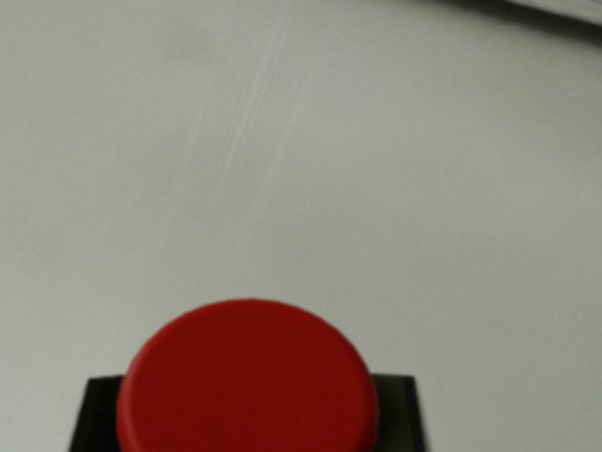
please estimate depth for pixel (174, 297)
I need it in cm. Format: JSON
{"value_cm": 53.9}

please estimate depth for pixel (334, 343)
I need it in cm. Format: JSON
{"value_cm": 13.7}

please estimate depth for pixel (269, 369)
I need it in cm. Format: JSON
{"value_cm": 13.5}

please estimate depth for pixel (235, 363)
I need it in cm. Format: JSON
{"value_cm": 13.5}

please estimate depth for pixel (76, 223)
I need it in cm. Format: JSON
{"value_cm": 56.6}

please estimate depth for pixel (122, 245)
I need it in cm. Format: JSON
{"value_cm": 55.8}

